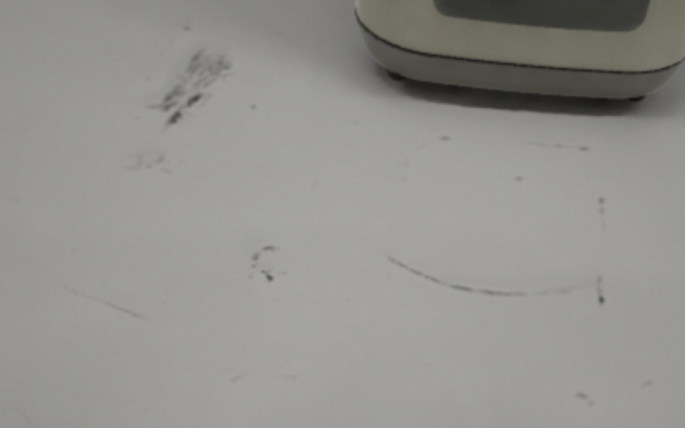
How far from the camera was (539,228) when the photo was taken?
1.084 ft

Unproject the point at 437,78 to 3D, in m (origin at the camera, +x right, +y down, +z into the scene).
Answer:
(0.040, -0.057, 0.381)

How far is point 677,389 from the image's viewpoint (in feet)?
0.896

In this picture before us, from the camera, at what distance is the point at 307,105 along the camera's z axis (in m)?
0.389

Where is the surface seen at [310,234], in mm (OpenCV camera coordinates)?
(-11, 8, 326)

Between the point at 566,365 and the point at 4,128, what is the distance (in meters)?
0.241

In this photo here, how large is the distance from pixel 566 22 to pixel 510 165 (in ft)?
0.197

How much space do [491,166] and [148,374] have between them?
160 mm

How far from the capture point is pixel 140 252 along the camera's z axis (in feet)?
1.042

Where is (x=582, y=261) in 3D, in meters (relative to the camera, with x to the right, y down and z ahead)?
(0.086, 0.017, 0.317)

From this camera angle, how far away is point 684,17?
0.355 m

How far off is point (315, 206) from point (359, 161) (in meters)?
0.033

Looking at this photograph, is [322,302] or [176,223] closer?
[322,302]

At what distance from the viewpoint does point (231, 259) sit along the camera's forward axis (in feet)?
1.035

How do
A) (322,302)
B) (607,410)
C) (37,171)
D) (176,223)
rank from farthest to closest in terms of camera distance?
(37,171) → (176,223) → (322,302) → (607,410)

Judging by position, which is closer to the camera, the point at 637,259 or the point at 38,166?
the point at 637,259

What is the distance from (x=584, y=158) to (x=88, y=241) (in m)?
0.196

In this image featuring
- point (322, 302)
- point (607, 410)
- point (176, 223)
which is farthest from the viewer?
point (176, 223)

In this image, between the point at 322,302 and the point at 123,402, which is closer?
the point at 123,402

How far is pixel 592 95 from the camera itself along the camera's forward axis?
377 millimetres

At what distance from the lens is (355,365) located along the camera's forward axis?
0.917 feet

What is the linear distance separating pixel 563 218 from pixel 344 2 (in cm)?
18.5

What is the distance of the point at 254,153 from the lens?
36.2 centimetres
